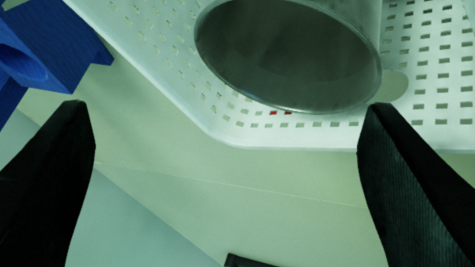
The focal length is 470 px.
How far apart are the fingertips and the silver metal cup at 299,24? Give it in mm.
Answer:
The gap from the gripper tips to the silver metal cup at 299,24 is around 112 mm.
